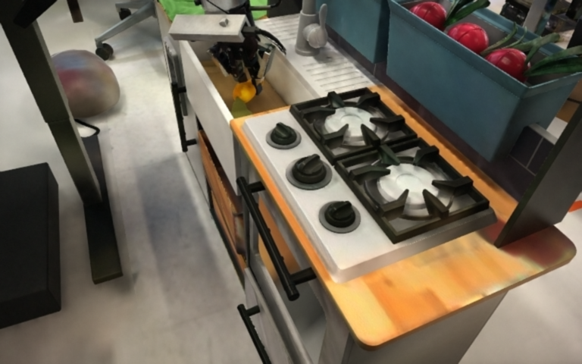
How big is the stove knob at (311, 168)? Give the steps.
Actual size ≈ 4.1 cm
Endpoints: (294, 178), (323, 163)
Apparent size = √((323 - 294)² + (178 - 163)²) = 33 px
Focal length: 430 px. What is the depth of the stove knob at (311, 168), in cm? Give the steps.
Depth = focal length × actual size / apparent size = 430 × 4.1 / 33 = 53.4 cm
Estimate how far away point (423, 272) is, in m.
0.46
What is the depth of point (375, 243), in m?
0.47
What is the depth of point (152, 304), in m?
1.06
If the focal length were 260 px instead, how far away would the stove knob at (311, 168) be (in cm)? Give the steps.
Depth = focal length × actual size / apparent size = 260 × 4.1 / 33 = 32.3 cm
